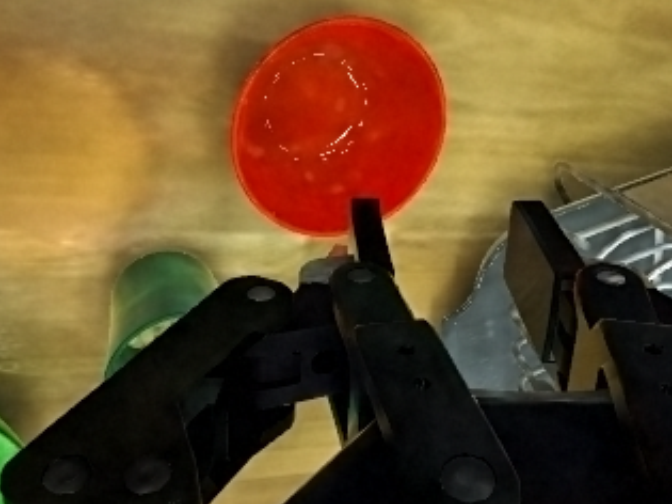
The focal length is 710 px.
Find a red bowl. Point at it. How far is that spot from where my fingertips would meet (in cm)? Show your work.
Where the fingertips would meet: pixel (442, 235), depth ≈ 17.4 cm
Red bowl: pixel (389, 118), depth ≈ 38.3 cm
Ahead = object depth − fingertip depth = 38.3 − 17.4 = 20.9 cm
Right of the fingertips ≈ 0.9 cm
Down from the fingertips ≈ -6.4 cm
Straight-line distance = √(ahead² + right² + down²) = √(20.9² + 0.9² + (-6.4)²) = 21.9 cm
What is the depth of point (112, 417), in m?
0.094
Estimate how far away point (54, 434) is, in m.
0.090
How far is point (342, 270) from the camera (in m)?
0.130
